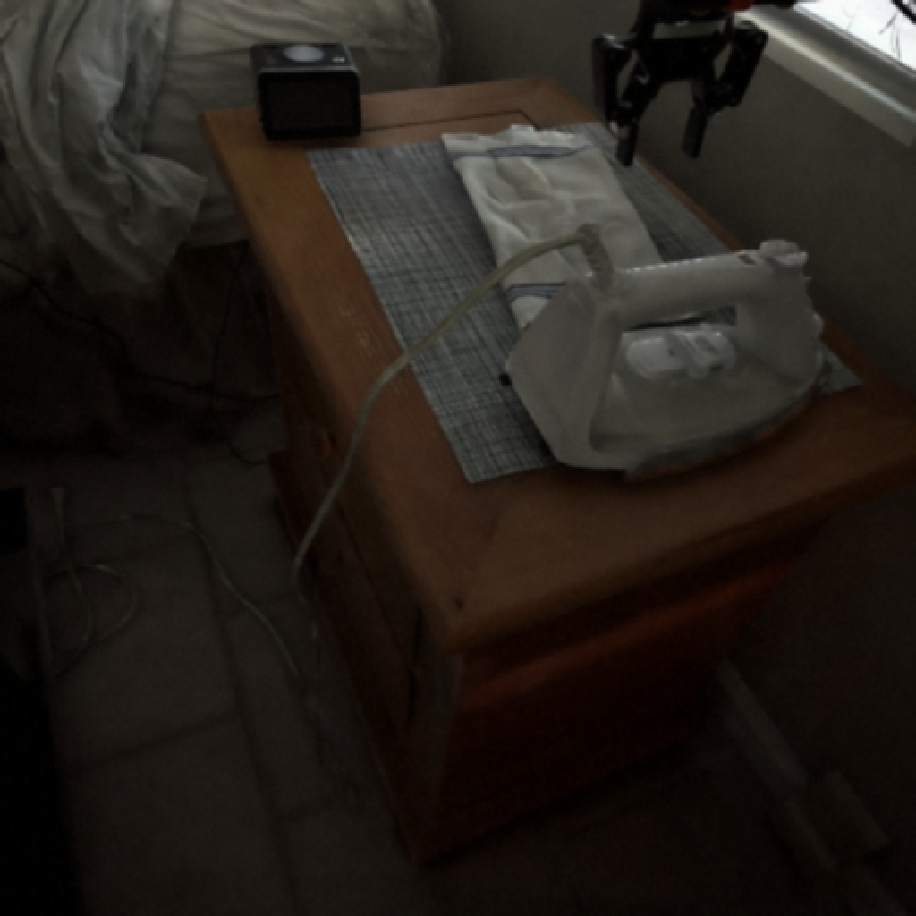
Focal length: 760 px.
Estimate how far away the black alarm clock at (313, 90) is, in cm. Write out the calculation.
True span ~ 10.0 cm
Endpoints: (254, 93), (359, 88)
Span in the image = sqrt((359 - 254)**2 + (93 - 88)**2) = 105 px
Distance = focal length * true span / span in the image = 760 * 10.0 / 105 = 72.4 cm
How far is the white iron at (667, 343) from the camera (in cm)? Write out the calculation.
True span ~ 13.9 cm
Endpoints: (654, 482), (675, 261)
Span in the image = sqrt((675 - 654)**2 + (482 - 261)**2) = 222 px
Distance = focal length * true span / span in the image = 760 * 13.9 / 222 = 47.6 cm
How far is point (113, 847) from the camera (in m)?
0.89
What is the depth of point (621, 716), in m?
0.84
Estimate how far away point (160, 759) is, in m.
0.96
